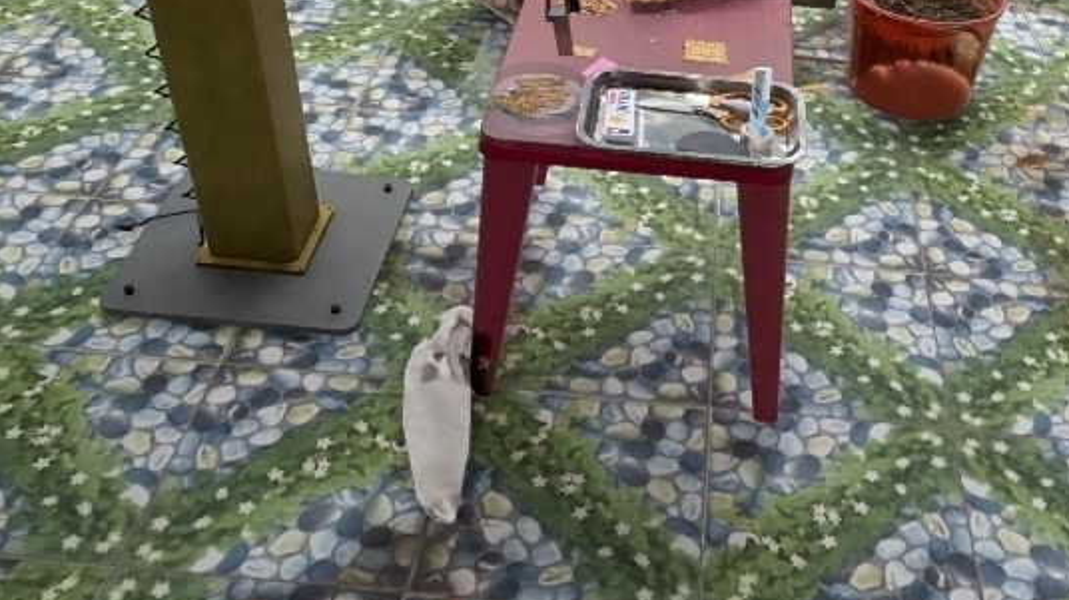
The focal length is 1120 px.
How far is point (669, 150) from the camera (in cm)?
146.8
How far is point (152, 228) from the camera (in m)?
2.059
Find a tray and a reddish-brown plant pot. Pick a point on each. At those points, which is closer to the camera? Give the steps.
Tray: at (657, 126), depth ≈ 154.8 cm
Reddish-brown plant pot: at (904, 26), depth ≈ 239.1 cm
Comparison: 154.8 < 239.1
Answer: tray
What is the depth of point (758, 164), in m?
1.478
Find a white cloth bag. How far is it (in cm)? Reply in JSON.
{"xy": [431, 411], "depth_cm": 168.9}
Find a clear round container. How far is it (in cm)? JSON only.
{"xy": [493, 86], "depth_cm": 159.9}
